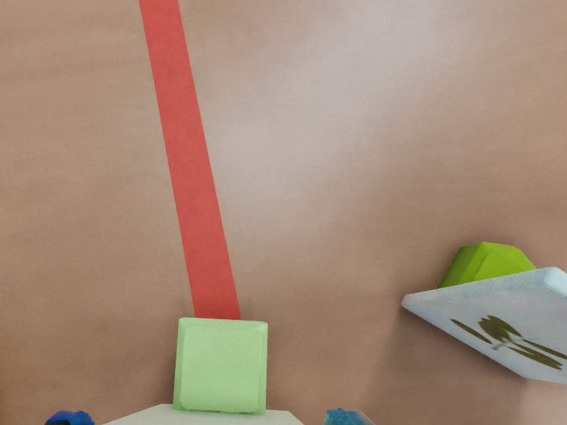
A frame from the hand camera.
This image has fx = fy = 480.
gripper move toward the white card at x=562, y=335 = right by 10 cm, up by 0 cm, forward by 2 cm
